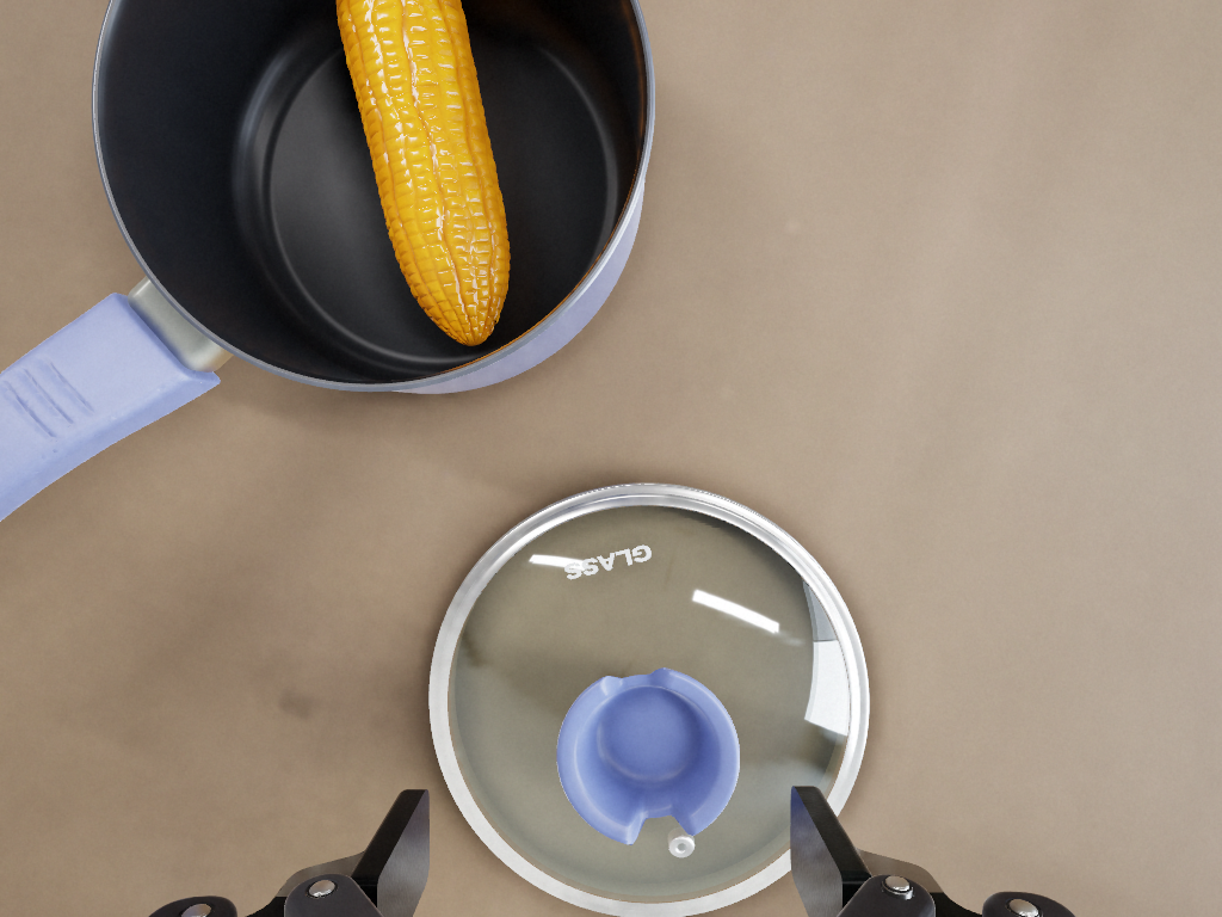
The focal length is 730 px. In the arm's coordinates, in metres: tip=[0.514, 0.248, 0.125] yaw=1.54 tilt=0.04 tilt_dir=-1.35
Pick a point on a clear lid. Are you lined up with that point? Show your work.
Clear lid: pixel (562, 731)
Spot straight below the gripper: (618, 696)
Offset right in the picture ~ -0.018 m
Offset up in the picture ~ -0.006 m
Picture right, in the arm's axes = (cos(yaw), sin(yaw)) = (cos(1.54), sin(1.54)) = (0.031, 1.000)
Picture up, in the arm's axes = (-sin(yaw), cos(yaw)) = (-1.000, 0.031)
Move = offset right * picture right + offset up * picture up = -0.018 * (0.031, 1.000) + (-0.006) * (-1.000, 0.031) = (0.005, -0.018) m
New position = tip + move = (0.514, 0.248) + (0.005, -0.018) = (0.519, 0.230) m
Length of the move = sqrt(0.005**2 + (-0.018)**2) = 0.019 m
Lined up (within 0.02 m)? 0.019 < 0.02, so yes
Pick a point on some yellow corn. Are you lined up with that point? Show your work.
Yellow corn: pixel (432, 134)
Spot straight below the gripper: (618, 696)
Offset right in the picture ~ -0.065 m
Offset up in the picture ~ 0.197 m
Picture right, in the arm's axes = (cos(yaw), sin(yaw)) = (cos(1.54), sin(1.54)) = (0.031, 1.000)
Picture up, in the arm's axes = (-sin(yaw), cos(yaw)) = (-1.000, 0.031)
Move = offset right * picture right + offset up * picture up = -0.065 * (0.031, 1.000) + 0.197 * (-1.000, 0.031) = (-0.199, -0.059) m
New position = tip + move = (0.514, 0.248) + (-0.199, -0.059) = (0.315, 0.189) m
Length of the move = sqrt((-0.199)**2 + (-0.059)**2) = 0.208 m
Lined up (within 0.02 m)? 0.208 >= 0.02, so no
